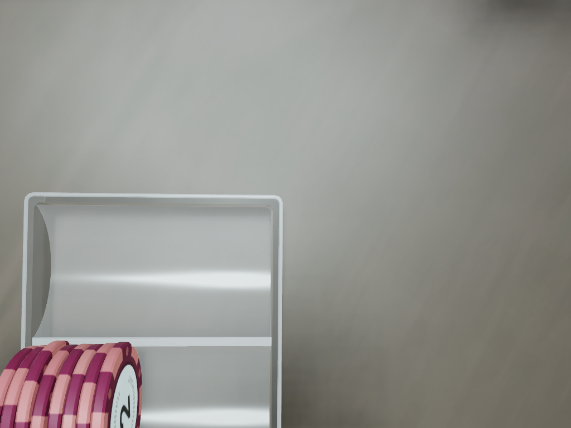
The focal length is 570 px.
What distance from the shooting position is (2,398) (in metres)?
0.144

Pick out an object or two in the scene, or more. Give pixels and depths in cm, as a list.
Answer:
- poker chip (54, 420): 14.2 cm

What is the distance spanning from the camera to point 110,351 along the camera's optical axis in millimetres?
156

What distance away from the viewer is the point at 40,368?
0.149 metres

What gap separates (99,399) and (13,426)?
0.070 ft

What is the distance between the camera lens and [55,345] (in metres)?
0.158

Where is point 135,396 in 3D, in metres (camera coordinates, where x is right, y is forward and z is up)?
(-0.045, 0.173, -0.055)

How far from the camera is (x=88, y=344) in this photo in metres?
0.164

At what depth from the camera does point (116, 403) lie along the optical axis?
0.502 feet

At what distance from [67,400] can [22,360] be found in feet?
0.065

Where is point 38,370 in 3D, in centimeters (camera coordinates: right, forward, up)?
(-6.4, 14.8, -4.0)

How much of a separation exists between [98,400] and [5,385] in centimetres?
2.4

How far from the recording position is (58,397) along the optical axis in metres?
0.144

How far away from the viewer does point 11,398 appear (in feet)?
0.472

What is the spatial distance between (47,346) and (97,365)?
0.057 ft
